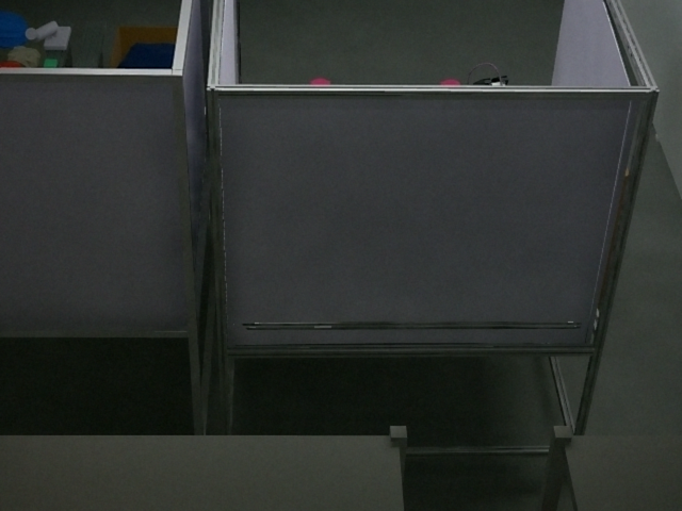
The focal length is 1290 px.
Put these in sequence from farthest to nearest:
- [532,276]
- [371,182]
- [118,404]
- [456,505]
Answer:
[118,404], [456,505], [532,276], [371,182]

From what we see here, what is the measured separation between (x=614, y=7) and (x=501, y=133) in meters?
0.631

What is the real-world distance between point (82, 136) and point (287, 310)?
0.904 meters

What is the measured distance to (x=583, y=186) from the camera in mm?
3943

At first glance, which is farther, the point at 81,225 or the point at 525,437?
the point at 525,437

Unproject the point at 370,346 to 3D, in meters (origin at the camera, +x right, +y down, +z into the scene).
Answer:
(0.098, 0.304, 4.314)

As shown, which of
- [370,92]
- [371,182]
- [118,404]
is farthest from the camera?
[118,404]

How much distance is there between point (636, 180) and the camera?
3891 millimetres

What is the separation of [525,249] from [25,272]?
1.586m

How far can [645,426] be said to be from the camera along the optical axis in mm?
4971

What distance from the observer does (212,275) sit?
5.357 meters

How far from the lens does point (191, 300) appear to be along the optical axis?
4138 mm

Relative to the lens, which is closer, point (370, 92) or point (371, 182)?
point (370, 92)

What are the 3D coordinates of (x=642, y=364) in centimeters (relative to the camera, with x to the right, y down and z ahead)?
(121.9, 44.2, 523.4)

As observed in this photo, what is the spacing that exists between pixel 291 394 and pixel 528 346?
110.8cm

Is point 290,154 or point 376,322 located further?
point 376,322

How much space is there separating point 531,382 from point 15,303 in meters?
2.078

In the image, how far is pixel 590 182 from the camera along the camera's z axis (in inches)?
154.85

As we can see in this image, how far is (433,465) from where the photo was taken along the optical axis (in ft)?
15.705

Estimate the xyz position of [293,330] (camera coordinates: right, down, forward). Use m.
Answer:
(-0.157, 0.249, 4.280)

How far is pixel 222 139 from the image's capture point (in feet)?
12.403

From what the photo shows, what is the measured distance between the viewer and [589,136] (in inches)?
150.58

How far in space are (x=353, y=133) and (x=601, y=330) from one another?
44.82 inches
